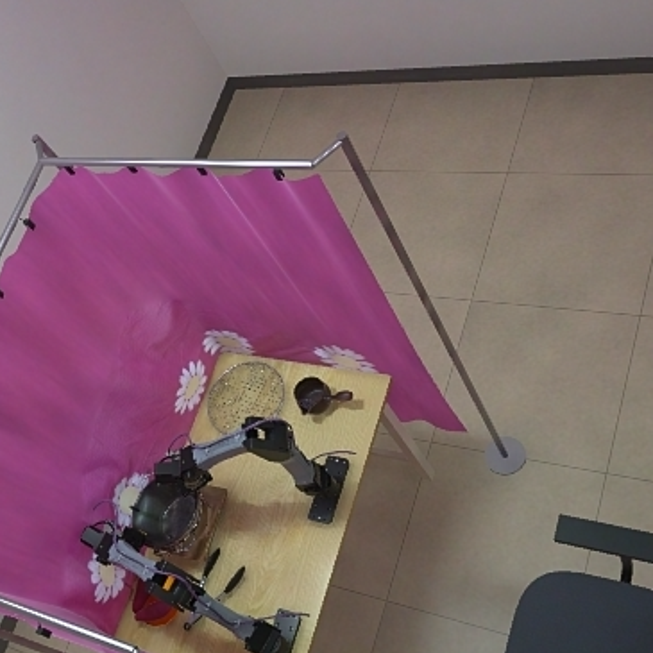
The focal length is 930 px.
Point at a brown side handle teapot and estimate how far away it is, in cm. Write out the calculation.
Location: (310, 401)
Edges: (313, 375), (329, 407)
Apparent size = sqrt((329 - 313)**2 + (407 - 375)**2) = 36 px
True size ~ 10.7 cm
Depth = focal length * true size / apparent size = 930 * 10.7 / 36 = 276.4 cm
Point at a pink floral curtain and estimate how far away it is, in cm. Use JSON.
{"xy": [195, 235], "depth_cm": 239.5}
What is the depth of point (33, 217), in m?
2.310
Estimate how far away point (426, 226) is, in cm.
386.8
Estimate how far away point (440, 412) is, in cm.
291.7
